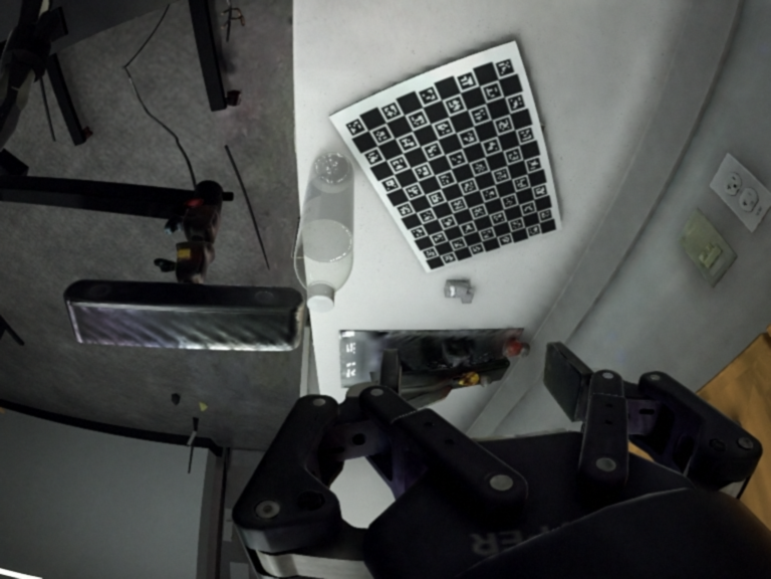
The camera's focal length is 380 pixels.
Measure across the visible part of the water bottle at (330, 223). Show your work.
True span ~ 6.9 cm
Edge pixels: (300, 222), (354, 224)
Apparent span = sqrt((354 - 300)**2 + (224 - 222)**2) = 54 px
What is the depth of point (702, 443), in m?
0.07
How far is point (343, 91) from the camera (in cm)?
49.7
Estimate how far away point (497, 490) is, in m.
0.07
